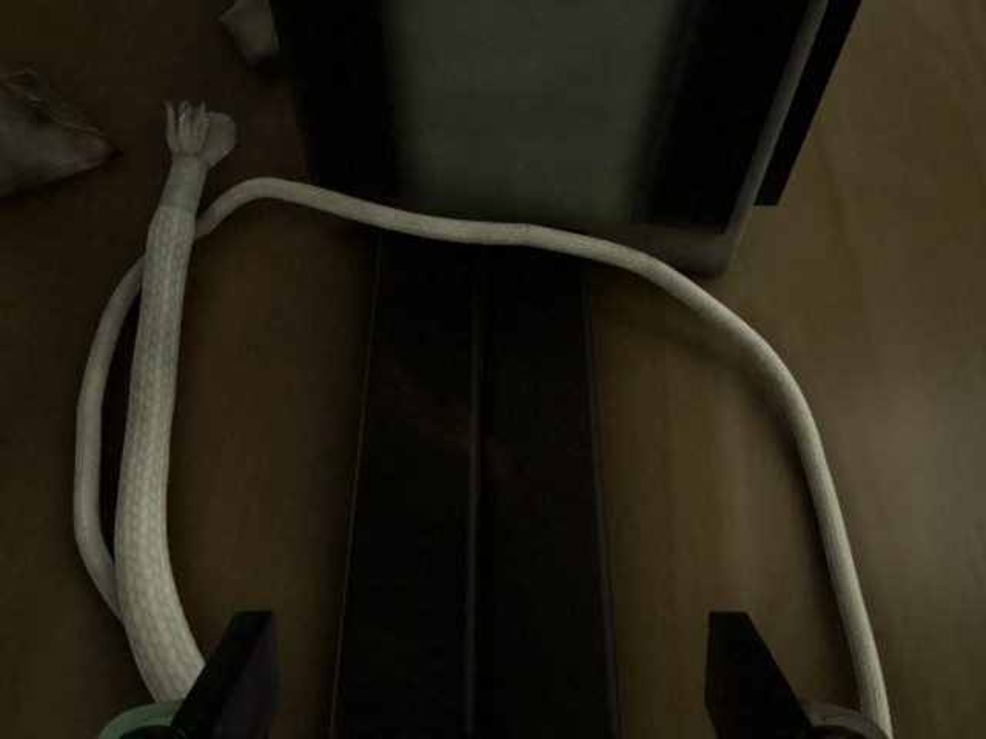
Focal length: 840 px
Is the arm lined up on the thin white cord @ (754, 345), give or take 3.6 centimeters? no
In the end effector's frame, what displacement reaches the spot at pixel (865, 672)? 8.9 centimeters right; 2.3 centimeters down; 1.5 centimeters forward
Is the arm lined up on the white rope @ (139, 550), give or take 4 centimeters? no
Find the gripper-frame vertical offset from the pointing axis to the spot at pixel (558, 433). 2.4 centimeters up
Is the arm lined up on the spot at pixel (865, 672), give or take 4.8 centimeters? no
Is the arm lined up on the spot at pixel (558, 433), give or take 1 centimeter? no
